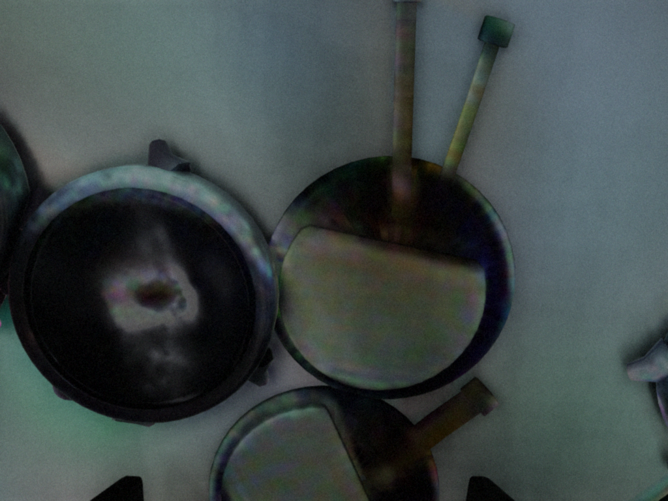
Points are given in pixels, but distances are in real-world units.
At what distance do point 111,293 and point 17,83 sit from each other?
0.126 ft

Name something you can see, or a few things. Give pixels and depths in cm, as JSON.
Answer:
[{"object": "round display", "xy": [433, 259], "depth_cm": 10.8}]

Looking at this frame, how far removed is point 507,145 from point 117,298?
0.069 m

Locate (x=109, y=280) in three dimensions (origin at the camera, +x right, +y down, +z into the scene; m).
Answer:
(-0.036, 0.005, 0.100)

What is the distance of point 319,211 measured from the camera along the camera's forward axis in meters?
0.108

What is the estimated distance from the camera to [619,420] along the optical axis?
118mm

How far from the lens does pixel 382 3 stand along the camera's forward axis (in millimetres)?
101

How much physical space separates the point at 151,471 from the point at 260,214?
0.179 feet

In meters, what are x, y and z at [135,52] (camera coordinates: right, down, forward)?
(-0.033, -0.032, 0.103)

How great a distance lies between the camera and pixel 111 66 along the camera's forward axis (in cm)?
10.3

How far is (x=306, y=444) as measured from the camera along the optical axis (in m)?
0.116

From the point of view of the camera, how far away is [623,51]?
0.103 m

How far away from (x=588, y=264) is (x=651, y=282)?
0.039 feet

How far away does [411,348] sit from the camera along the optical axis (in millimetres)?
112

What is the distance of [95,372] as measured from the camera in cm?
10.3
